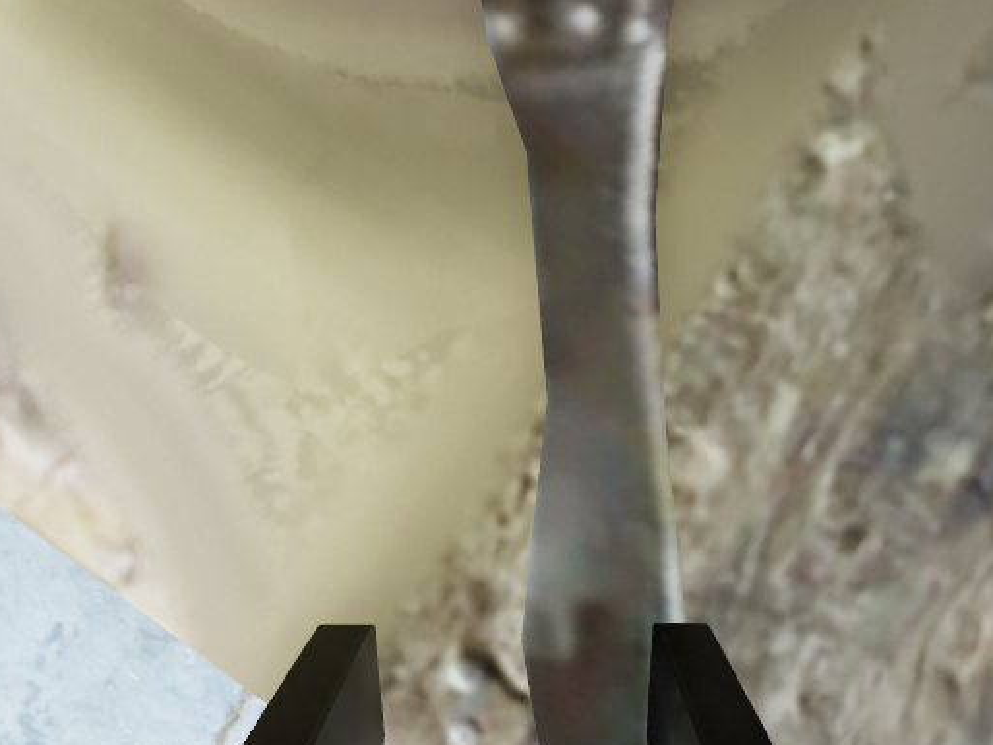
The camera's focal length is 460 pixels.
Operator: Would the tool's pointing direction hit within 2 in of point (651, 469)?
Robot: yes
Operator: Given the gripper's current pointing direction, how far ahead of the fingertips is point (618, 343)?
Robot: about 1.0 cm
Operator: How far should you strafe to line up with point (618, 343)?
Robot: 1.6 cm right
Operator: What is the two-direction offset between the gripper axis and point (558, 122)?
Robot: 0.7 cm right, then 8.4 cm up
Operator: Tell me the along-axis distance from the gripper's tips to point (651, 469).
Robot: about 0.7 cm
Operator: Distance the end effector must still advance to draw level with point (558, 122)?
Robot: about 1.7 cm
